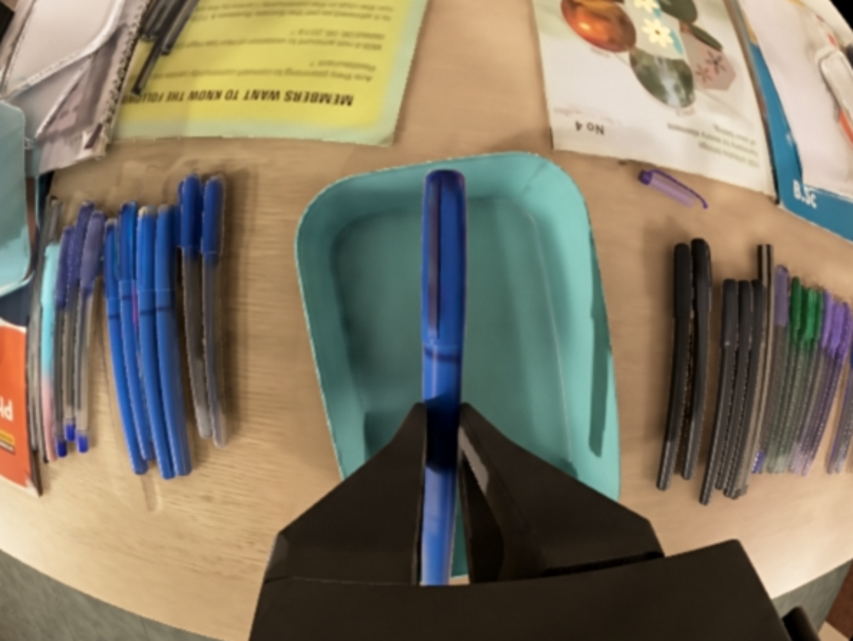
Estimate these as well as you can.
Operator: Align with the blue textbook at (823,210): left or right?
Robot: right
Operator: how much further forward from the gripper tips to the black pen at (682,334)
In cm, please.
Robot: about 7.7 centimeters
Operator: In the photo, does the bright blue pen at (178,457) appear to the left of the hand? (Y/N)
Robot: Y
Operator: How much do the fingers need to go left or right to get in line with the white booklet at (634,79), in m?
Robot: 0.126 meters to the right
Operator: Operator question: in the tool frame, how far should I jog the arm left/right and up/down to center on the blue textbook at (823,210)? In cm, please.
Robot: 31.8 centimeters to the right, then 7.9 centimeters up
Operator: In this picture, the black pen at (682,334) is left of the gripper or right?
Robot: right
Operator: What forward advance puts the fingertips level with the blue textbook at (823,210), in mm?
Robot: about 127 millimeters
